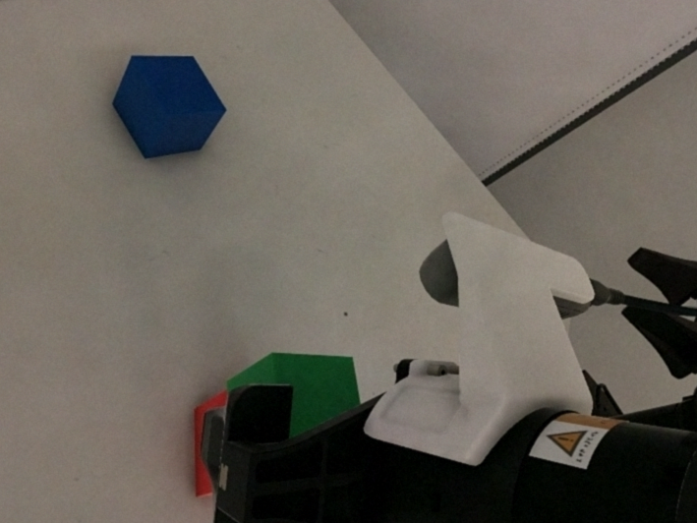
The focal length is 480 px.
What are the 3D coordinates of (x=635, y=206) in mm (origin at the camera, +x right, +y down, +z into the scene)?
(496, -94, 835)

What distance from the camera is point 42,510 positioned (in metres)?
0.228

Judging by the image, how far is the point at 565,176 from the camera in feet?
2.819

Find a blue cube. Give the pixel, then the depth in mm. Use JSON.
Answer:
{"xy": [175, 106], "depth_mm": 328}

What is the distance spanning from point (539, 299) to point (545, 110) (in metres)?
0.658

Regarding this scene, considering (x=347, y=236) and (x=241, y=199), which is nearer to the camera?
(x=241, y=199)

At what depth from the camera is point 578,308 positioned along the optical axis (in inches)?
8.00

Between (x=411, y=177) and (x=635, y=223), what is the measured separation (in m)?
0.512

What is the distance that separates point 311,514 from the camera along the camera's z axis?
0.152 m

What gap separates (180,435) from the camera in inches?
11.11

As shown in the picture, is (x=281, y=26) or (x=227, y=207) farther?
(x=281, y=26)

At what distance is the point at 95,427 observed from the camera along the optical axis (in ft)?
0.845

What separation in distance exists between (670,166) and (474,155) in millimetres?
310

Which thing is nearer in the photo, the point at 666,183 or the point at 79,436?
the point at 79,436

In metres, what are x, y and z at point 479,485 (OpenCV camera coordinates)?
(0.035, 0.060, 0.129)

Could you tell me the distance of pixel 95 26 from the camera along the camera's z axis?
38.1 centimetres

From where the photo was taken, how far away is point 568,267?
19.9 cm

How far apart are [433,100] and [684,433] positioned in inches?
29.72
